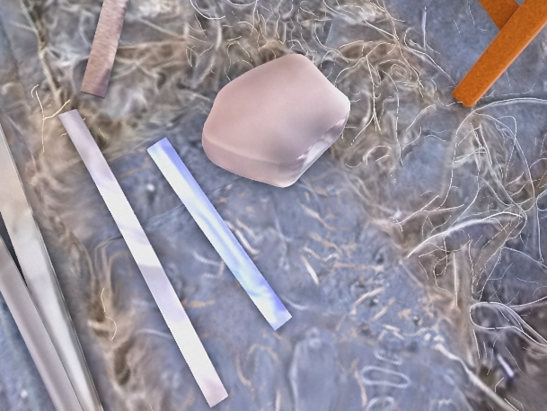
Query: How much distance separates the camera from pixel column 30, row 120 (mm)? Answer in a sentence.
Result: Along the camera's viewing axis, pixel column 30, row 120 is 405 millimetres out.
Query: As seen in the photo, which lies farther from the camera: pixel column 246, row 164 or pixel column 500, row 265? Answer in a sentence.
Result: Of pixel column 246, row 164 and pixel column 500, row 265, the more remote from the camera is pixel column 500, row 265.
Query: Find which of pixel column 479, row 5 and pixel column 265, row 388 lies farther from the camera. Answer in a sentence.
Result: Between pixel column 479, row 5 and pixel column 265, row 388, the more distant from the lens is pixel column 479, row 5.
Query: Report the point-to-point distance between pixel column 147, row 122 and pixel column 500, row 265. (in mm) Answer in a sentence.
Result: In the real scene, pixel column 147, row 122 and pixel column 500, row 265 are separated by 507 millimetres, point to point.
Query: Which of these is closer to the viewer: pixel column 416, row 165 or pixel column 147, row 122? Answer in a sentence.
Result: Of pixel column 147, row 122 and pixel column 416, row 165, the one nearer the lens is pixel column 147, row 122.
